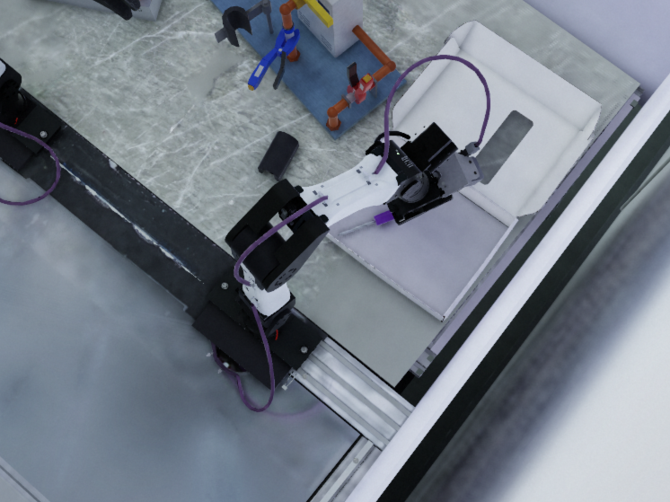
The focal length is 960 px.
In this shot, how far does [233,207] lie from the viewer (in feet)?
5.59

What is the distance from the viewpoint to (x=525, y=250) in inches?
96.38

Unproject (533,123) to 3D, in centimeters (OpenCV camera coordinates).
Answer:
(34.7, -22.3, 168.2)

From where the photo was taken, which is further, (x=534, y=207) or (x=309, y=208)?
(x=534, y=207)

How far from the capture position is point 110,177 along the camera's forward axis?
172.1 cm

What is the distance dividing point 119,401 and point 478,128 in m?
0.77

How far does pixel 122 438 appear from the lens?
1.61 m

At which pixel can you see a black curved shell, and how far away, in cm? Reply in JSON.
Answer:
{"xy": [275, 153], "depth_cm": 168.2}

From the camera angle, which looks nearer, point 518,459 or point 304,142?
point 518,459

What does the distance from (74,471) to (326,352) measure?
463 mm

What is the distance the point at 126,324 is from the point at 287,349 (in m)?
0.29

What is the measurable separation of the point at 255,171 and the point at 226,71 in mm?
200

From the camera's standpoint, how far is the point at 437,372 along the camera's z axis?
2.38m

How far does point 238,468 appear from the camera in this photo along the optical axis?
1.60 meters

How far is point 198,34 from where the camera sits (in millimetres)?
1782

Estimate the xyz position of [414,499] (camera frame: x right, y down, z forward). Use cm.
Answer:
(16.3, 50.9, 196.6)

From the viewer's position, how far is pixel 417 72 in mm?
1752
